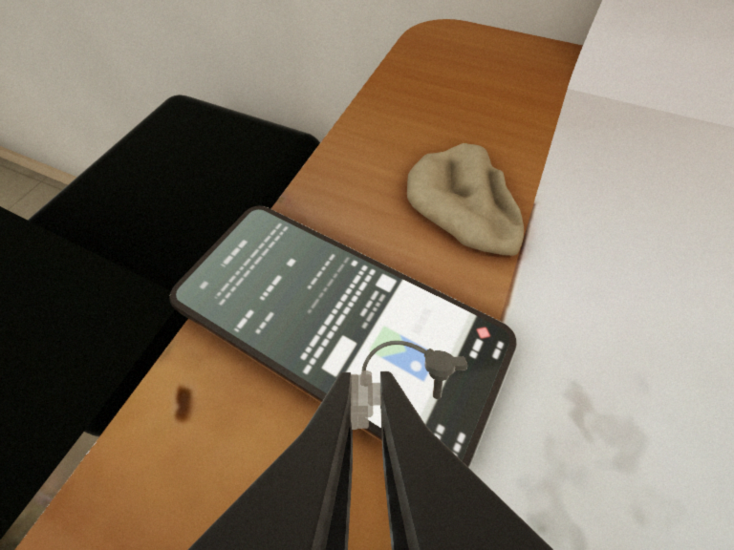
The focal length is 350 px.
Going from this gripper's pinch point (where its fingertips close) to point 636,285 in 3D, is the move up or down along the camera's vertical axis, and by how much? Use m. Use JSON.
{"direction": "up", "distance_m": 0.029}

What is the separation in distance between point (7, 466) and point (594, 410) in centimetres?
31.1

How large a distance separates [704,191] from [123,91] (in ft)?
2.746

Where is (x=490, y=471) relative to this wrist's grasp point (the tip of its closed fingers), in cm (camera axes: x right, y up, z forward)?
(5.1, -4.7, 3.8)

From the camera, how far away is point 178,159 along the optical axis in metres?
0.438

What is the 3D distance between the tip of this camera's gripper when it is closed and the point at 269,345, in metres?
0.072

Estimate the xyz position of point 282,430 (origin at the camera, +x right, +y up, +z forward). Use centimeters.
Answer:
(-3.7, -6.8, 15.6)

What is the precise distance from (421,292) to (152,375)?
135mm

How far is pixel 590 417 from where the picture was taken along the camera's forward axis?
6.15 inches

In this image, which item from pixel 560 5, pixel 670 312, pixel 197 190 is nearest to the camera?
pixel 670 312

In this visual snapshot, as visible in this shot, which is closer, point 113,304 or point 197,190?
point 113,304

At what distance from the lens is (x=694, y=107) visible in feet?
0.843

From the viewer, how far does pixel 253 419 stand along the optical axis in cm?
15.8

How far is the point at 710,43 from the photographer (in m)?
0.257

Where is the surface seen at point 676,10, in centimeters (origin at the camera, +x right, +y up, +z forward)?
(22.4, 19.2, 25.7)

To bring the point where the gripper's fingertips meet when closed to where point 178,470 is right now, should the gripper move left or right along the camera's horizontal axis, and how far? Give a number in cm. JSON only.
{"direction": "left", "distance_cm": 7.9}

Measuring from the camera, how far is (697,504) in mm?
140

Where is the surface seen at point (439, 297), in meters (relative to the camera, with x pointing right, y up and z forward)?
(0.036, -0.011, 0.175)

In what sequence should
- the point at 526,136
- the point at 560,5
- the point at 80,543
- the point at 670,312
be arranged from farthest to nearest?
the point at 560,5 → the point at 526,136 → the point at 670,312 → the point at 80,543

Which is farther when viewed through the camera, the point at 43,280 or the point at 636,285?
the point at 43,280

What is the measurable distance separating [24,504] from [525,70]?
1.434 ft

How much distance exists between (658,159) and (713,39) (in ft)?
0.373

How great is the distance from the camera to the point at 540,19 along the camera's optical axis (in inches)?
12.03

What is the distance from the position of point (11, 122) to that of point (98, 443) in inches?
52.61

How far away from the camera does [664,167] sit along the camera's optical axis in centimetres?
23.0

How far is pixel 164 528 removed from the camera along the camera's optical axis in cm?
13.9

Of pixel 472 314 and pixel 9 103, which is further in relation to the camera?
pixel 9 103
